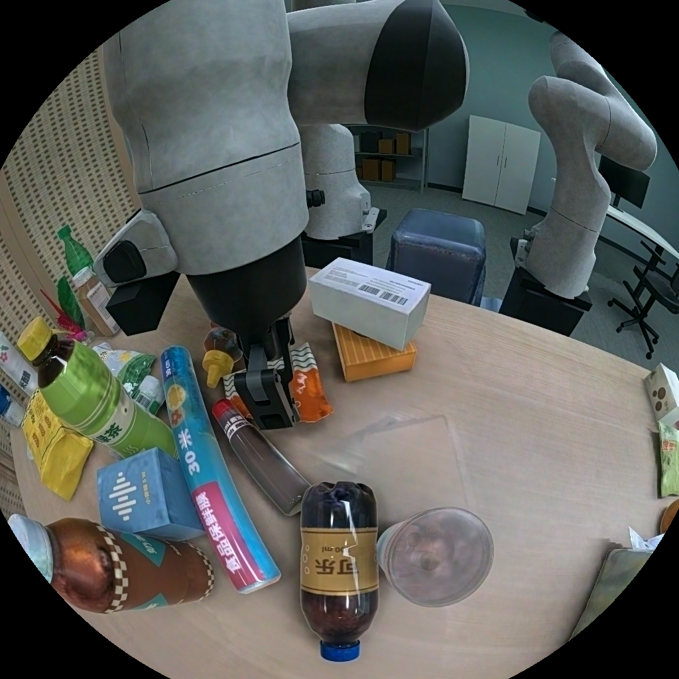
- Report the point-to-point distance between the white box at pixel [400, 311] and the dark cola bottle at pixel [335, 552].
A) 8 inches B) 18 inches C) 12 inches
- A
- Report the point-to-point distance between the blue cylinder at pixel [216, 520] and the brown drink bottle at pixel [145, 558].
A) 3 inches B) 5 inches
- A
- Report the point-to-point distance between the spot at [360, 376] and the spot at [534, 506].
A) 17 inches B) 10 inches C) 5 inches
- B
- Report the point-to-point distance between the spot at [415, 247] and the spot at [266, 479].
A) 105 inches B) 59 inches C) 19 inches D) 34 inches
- C
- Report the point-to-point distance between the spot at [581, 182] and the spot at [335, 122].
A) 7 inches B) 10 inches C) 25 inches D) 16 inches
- D
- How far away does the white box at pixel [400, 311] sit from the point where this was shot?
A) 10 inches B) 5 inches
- A
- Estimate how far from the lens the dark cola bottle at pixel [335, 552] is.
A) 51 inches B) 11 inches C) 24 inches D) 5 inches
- D
